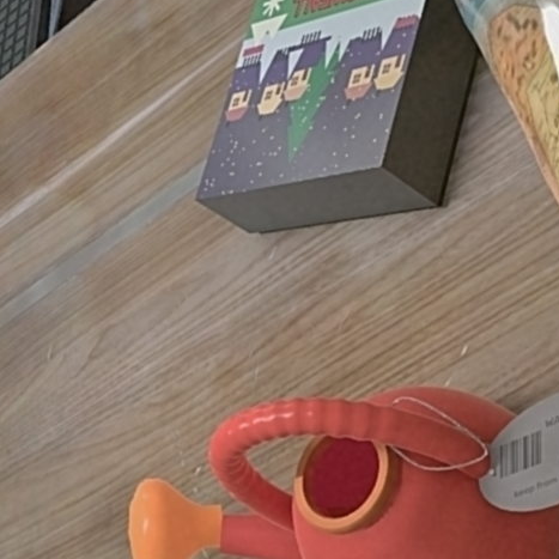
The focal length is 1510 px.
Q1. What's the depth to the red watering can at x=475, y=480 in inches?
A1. The range from the camera to the red watering can at x=475, y=480 is 25.5 inches.

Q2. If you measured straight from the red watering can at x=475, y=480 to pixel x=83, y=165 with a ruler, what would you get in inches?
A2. From the red watering can at x=475, y=480 to pixel x=83, y=165 it is 22.5 inches.

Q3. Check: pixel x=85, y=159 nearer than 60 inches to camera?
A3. Yes.

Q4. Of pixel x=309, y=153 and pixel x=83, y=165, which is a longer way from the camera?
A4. Of pixel x=309, y=153 and pixel x=83, y=165, the more remote from the camera is pixel x=83, y=165.

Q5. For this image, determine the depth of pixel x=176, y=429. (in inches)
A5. Pixel x=176, y=429 lies at roughly 36.1 inches from the camera.

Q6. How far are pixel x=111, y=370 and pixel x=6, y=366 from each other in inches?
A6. Between pixel x=111, y=370 and pixel x=6, y=366, the distance is 5.2 inches.

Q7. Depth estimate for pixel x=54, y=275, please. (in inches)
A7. Pixel x=54, y=275 appears at a camera distance of 43.3 inches.

